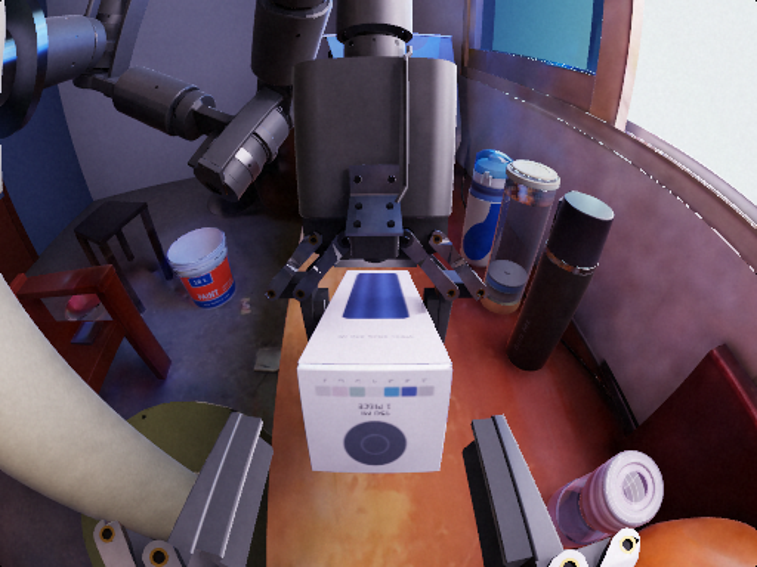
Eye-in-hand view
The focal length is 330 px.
Prompt: Could you work out how far sideways the hand has to go to line up with the black flask seen at (x=547, y=318)? Answer in a sentence.
Response: For the fingers to line up with the black flask seen at (x=547, y=318), the hand should shift 19.7cm to the right.

Prompt: In the direction the gripper is pointing, how far off is the black flask seen at (x=547, y=318)? Answer in a sentence.
Response: Along where the gripper points, the separation between its tips and the black flask seen at (x=547, y=318) is 19.7cm.

Prompt: can u tell if the clear bottle seen at (x=504, y=259) is left or right of gripper
Answer in a sentence.
Response: For alignment with the clear bottle seen at (x=504, y=259), the direction of travel is right.

Prompt: Robot self-check: advance 20cm in gripper direction; still short of the clear bottle seen at (x=504, y=259)?
Response: Yes.

Prompt: Align with pixel (x=601, y=381): left or right? Answer in a sentence.
Response: To bring the tool in line with pixel (x=601, y=381), nudge it right.

Prompt: What advance is still needed to bring the fingertips level with pixel (x=401, y=117)? Answer in a sentence.
Response: The approach-axis offset between the TCP and pixel (x=401, y=117) is 9.7cm.

Prompt: Sideways and up-down adjustment to point the claw at pixel (x=595, y=228)? Answer in a sentence.
Response: Lining up the fingers on pixel (x=595, y=228) means moving them 20.7cm to the right and 3.4cm up.

